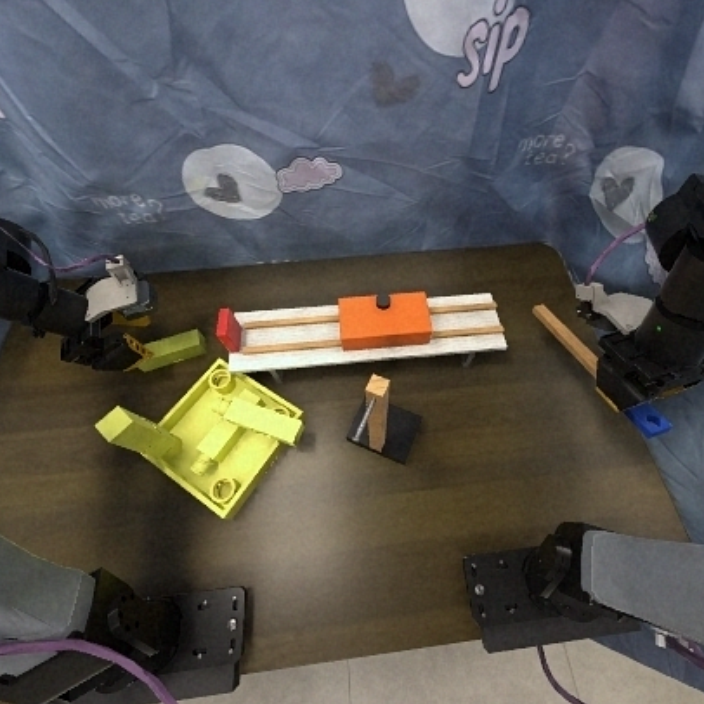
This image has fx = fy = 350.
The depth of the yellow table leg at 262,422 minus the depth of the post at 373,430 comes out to 79 millimeters.
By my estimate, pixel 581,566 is 297 millimeters from the camera.
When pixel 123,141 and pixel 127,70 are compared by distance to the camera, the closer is pixel 127,70.
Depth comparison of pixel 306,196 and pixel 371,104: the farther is pixel 306,196.
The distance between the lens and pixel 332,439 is 531 millimeters.
